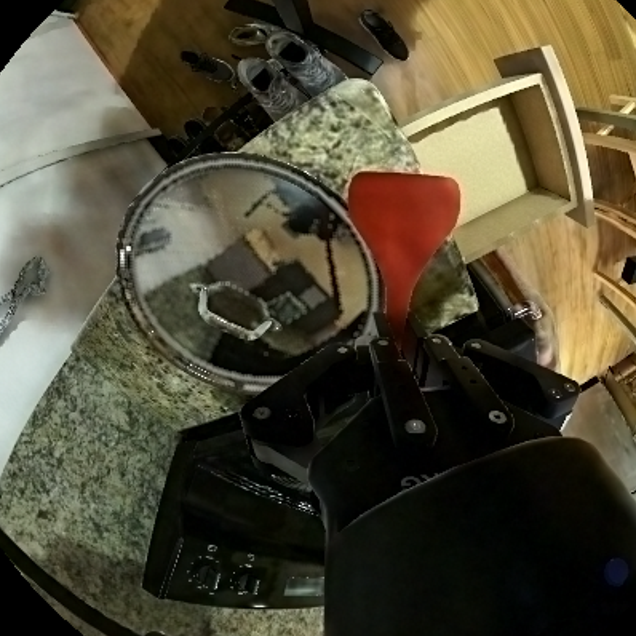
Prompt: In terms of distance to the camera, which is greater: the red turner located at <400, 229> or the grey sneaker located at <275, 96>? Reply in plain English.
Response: Looks like the grey sneaker.

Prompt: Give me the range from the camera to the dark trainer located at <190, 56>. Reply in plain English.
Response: Depth: 0.668 metres.

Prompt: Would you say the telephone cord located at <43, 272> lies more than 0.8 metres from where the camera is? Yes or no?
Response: No.

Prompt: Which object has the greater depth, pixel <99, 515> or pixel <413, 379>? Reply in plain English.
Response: The farther one is pixel <99, 515>.

